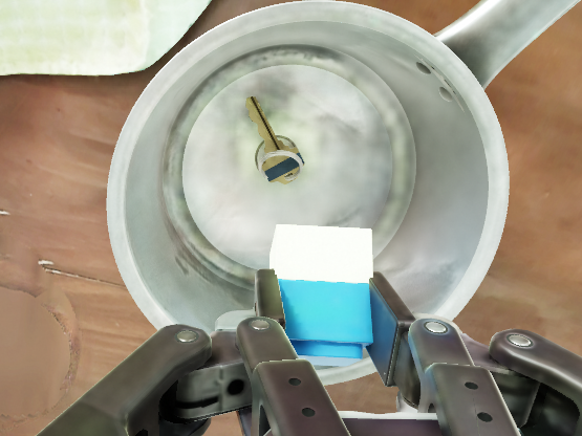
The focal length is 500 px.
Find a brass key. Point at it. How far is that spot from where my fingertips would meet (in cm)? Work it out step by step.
Where the fingertips would meet: at (316, 293), depth ≈ 17.2 cm
Brass key: at (283, 158), depth ≈ 25.5 cm
Forward = object depth - fingertip depth = 25.5 - 17.2 = 8.3 cm
Right of the fingertips ≈ -0.3 cm
Down from the fingertips ≈ -6.4 cm
Distance = sqrt(forward^2 + right^2 + down^2) = sqrt(8.3^2 + (-0.3)^2 + (-6.4)^2) = 10.5 cm
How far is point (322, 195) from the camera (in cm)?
26.7
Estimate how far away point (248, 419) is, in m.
0.12
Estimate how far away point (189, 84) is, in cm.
21.1
